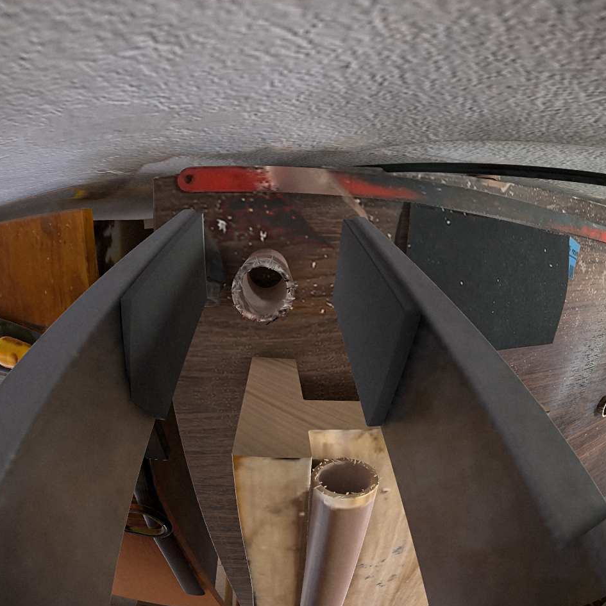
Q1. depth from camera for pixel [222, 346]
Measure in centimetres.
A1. 15.3 cm

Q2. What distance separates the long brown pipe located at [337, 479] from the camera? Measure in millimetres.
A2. 95 mm

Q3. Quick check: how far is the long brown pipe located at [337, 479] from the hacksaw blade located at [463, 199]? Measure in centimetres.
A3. 14.3 cm

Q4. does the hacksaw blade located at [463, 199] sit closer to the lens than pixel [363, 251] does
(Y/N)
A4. N

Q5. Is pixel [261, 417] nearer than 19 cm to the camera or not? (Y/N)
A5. Y

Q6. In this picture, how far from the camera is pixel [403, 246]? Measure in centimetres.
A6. 14.9 cm

